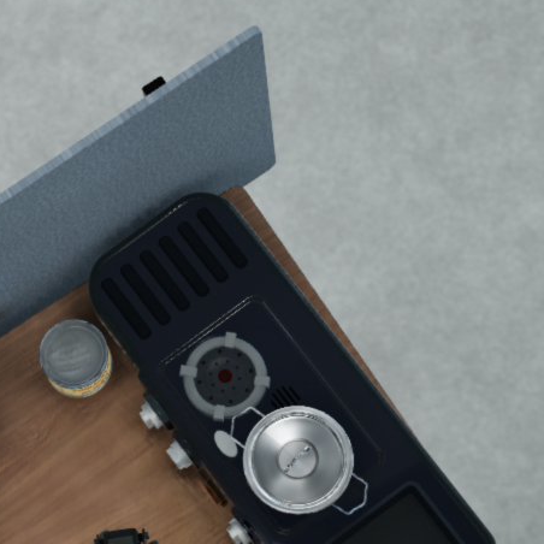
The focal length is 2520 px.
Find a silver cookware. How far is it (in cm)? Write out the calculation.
Pixel: (306, 445)
Endpoints: (243, 459), (352, 459)
Size in the image = 352 - 243 = 109 px
Real size ≈ 10.1 cm
Depth = focal length * real size / size in the image = 2520 * 10.1 / 109 = 233.5 cm
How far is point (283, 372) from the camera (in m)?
2.400
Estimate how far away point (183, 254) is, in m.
2.440
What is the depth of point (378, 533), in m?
2.387
